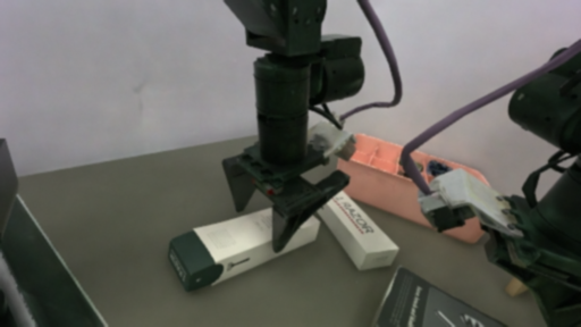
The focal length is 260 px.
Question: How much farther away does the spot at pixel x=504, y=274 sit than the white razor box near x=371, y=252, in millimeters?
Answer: 76 mm.

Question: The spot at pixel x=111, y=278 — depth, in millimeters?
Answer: 276 mm.

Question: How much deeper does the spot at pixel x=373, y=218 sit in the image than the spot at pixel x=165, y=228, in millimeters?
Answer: 140 mm.

